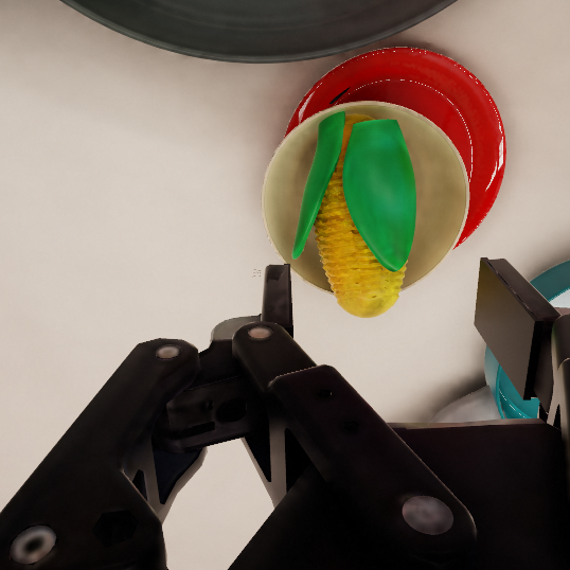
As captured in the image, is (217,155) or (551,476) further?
(217,155)

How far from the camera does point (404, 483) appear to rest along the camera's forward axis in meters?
0.08

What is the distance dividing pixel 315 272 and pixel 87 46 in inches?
5.24

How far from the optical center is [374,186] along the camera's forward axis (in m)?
0.21

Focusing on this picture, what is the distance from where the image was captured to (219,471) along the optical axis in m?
0.33

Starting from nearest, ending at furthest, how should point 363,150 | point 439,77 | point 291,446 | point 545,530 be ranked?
point 545,530
point 291,446
point 363,150
point 439,77

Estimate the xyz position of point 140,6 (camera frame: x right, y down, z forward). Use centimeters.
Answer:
(-5.4, -10.3, 21.8)

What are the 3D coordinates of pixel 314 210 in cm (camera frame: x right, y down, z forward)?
(1.1, -2.8, 22.6)

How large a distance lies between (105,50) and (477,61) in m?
0.15

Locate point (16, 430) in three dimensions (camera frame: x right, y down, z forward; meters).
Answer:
(-0.144, 0.078, 0.319)

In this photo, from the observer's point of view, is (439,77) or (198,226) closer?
(439,77)

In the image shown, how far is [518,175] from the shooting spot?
26.6 centimetres

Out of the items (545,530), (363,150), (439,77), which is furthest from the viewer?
(439,77)

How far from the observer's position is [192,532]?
0.35 metres

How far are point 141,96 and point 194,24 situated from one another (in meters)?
0.04

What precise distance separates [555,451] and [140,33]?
0.608ft

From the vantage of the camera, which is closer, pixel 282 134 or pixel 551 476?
pixel 551 476

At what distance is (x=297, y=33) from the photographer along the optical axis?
0.22 m

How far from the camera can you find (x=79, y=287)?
0.28 metres

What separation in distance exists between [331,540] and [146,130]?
21.4 cm

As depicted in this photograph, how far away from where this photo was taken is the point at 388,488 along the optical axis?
7.8cm

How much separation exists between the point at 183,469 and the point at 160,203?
17.1cm

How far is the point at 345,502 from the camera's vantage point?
3.19 inches
